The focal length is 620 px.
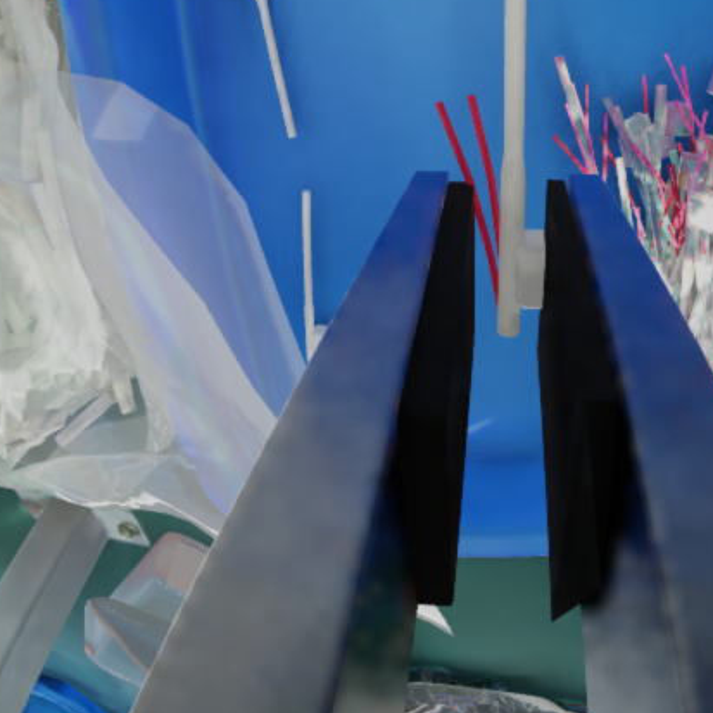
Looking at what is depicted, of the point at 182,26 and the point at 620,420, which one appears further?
the point at 182,26

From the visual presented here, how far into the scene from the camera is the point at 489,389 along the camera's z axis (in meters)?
0.212

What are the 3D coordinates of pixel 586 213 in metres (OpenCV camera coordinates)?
(0.023, -0.014, 0.057)

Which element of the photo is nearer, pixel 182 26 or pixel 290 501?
pixel 290 501

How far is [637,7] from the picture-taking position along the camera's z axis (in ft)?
0.418

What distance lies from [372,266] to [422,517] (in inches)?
0.83

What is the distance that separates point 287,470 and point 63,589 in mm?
323

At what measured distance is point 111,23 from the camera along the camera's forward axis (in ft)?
0.425

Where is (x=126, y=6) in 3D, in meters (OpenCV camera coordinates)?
(-0.062, -0.084, 0.132)

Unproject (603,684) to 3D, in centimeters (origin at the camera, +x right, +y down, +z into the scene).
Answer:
(1.5, 2.3, 3.6)

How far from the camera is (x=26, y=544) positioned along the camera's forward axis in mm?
299

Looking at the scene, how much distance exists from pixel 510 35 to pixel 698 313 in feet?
0.420

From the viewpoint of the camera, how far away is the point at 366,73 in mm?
155

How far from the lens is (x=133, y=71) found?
0.463ft

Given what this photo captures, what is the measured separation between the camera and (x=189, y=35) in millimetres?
155

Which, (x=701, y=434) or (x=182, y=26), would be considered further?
(x=182, y=26)

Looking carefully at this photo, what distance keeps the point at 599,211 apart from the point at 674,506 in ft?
0.123

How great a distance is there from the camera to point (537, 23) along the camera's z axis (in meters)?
0.137

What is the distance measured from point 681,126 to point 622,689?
146mm

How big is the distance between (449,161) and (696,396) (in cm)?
14.3

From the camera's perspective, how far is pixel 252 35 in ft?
0.506
